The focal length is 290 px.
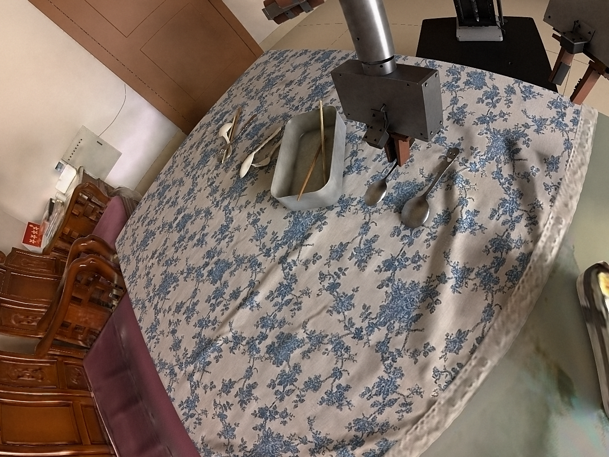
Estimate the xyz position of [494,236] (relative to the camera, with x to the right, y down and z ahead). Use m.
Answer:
(0.275, 0.012, 0.358)

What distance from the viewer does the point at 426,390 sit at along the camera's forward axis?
319 millimetres

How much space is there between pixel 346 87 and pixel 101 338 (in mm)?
1262

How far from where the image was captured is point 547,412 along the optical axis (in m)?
0.222

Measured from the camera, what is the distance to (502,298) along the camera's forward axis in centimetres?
31.9

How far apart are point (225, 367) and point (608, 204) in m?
0.720

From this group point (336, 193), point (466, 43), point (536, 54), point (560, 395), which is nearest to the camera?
point (560, 395)

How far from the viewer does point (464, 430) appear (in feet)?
0.892

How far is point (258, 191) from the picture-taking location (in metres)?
0.649

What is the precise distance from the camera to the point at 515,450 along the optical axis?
22.2 cm

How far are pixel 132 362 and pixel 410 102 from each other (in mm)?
1058

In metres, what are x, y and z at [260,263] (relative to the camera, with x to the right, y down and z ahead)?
(-0.084, 0.069, 0.554)

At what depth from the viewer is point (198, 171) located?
834mm

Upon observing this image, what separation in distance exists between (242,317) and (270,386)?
14.2cm

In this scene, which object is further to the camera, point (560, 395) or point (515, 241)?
point (515, 241)

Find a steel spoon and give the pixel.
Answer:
(370,198)

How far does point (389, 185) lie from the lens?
0.486 meters

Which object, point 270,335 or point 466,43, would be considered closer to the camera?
point 270,335
